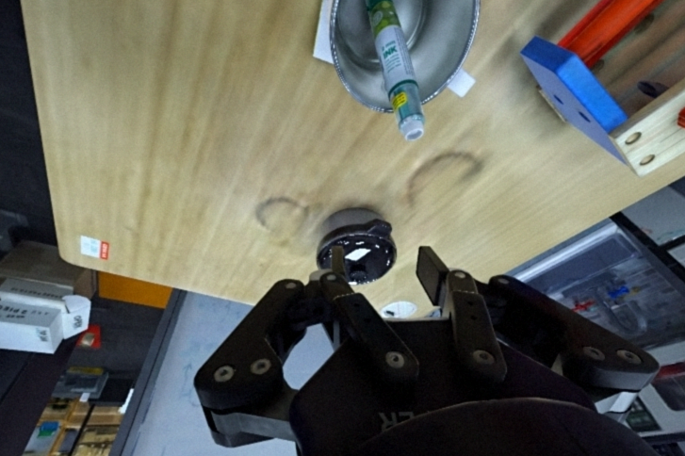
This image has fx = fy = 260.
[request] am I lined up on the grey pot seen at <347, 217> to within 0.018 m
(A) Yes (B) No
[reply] B
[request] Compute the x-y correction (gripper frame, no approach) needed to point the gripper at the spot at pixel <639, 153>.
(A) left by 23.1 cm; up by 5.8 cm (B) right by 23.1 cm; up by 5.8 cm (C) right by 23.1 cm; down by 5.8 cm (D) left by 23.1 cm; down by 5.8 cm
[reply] B
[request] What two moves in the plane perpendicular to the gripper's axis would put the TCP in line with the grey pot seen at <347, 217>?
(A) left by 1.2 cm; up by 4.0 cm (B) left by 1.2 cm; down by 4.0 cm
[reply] B
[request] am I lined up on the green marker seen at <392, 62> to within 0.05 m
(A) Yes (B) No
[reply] B
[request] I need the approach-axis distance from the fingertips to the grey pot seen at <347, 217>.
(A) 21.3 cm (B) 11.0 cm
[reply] A
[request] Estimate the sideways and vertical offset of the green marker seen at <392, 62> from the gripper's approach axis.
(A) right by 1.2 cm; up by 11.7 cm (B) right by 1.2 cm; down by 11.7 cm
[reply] A
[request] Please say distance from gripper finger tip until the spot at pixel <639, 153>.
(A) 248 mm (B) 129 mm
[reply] A
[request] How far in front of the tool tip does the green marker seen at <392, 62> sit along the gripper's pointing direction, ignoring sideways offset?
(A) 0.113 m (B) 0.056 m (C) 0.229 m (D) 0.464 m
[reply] B
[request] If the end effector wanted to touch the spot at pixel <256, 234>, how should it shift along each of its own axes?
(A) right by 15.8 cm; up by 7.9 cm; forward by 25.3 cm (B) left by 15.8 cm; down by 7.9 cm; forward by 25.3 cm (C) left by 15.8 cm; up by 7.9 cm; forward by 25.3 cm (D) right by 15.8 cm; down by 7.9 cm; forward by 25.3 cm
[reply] B
